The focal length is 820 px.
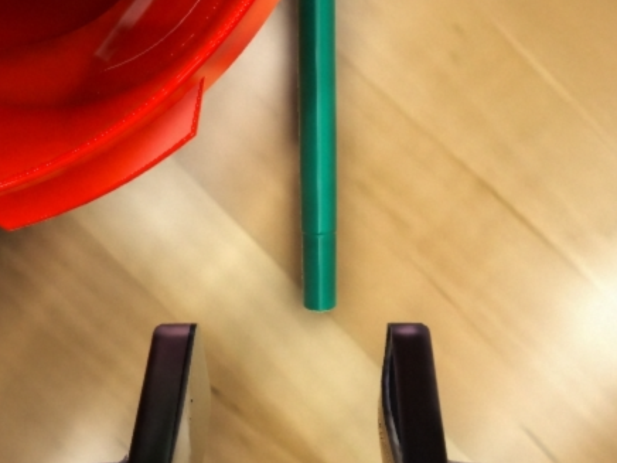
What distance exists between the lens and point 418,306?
0.19 m

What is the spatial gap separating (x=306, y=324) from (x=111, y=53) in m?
0.08

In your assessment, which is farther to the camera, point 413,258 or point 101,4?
point 413,258

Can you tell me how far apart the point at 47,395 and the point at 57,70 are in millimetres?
77

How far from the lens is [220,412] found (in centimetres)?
19.8

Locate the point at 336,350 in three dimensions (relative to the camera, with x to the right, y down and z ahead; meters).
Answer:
(0.007, 0.028, 0.196)

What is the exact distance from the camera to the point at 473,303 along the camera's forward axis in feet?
0.64

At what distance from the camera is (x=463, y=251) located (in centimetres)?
19.2

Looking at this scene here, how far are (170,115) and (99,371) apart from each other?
0.10 meters

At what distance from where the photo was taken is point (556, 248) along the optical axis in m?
0.19

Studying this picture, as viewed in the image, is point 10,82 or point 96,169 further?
point 10,82

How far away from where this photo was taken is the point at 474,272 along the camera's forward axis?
19.3cm

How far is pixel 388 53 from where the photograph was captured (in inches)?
7.41

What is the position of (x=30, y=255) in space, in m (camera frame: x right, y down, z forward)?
(-0.066, 0.006, 0.195)

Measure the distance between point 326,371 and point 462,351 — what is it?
0.03 metres

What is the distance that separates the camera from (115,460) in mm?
200

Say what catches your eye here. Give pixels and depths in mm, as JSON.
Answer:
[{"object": "green pen", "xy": [323, 271], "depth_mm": 185}]

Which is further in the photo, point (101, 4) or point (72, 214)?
point (72, 214)
